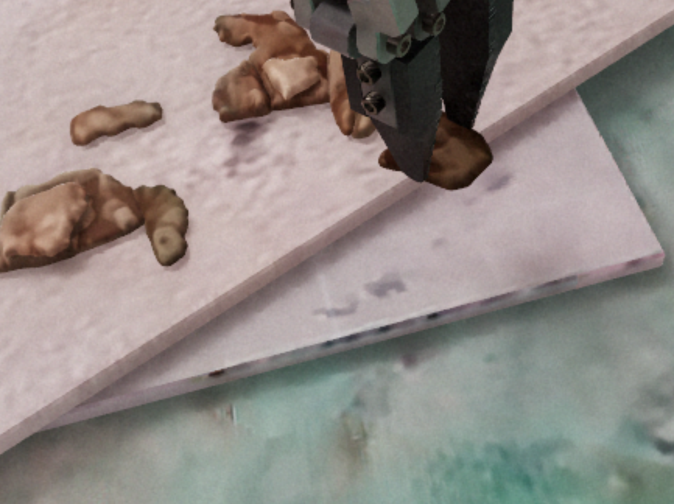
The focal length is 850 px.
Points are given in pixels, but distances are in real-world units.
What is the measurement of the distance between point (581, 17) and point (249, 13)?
125 millimetres

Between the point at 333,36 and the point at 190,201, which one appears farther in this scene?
the point at 190,201

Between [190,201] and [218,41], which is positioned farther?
[218,41]

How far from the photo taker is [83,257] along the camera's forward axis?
27.1 centimetres

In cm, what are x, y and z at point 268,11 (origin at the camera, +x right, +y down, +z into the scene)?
(-2.6, -9.3, 32.4)

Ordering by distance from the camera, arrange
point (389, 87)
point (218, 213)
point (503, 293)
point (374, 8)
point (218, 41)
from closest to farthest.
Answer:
1. point (374, 8)
2. point (389, 87)
3. point (503, 293)
4. point (218, 213)
5. point (218, 41)

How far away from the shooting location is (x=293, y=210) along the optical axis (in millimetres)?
270

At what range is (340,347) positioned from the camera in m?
0.254

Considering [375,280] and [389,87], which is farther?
[375,280]

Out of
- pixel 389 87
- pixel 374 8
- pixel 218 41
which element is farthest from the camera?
pixel 218 41

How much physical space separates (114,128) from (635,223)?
177mm

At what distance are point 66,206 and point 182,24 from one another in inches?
3.72

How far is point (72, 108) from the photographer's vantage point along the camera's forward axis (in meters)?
0.309

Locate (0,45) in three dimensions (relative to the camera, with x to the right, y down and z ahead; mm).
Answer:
(-130, -80, 333)

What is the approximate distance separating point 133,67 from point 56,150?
0.043 meters

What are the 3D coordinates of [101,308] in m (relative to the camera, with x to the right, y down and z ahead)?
(-0.070, 0.017, 0.260)

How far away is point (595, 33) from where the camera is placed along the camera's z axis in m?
0.296

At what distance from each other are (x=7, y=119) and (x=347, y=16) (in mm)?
185

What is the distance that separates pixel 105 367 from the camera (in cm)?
24.9

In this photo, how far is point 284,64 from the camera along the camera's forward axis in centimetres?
29.5

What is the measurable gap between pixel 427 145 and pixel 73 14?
0.188m

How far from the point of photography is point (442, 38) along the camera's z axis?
221 mm

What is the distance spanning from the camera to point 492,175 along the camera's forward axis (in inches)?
10.88
